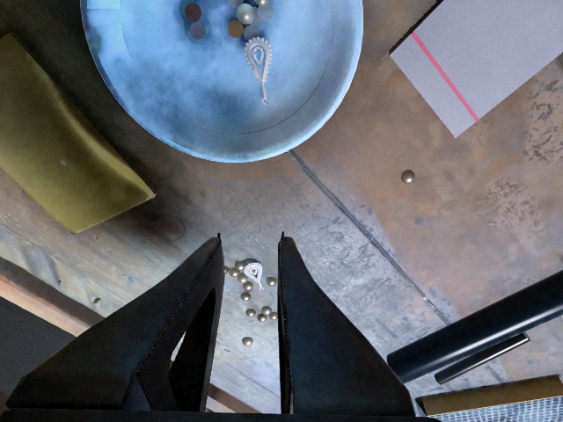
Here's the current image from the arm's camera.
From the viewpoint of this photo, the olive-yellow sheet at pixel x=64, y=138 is seventeen centimetres away.
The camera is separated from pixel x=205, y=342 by eleven centimetres.
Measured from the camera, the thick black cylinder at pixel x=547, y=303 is twenty centimetres away.
